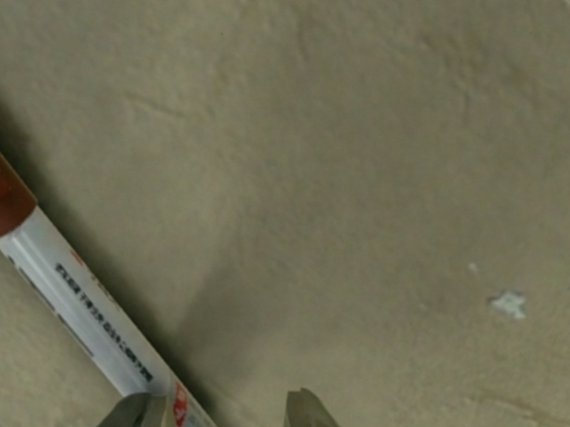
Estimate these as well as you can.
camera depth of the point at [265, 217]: 15.2 cm
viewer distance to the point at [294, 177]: 14.9 cm
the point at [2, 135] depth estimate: 14.0 cm
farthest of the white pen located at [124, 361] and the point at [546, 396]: The point at [546, 396]
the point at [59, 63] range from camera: 13.5 cm
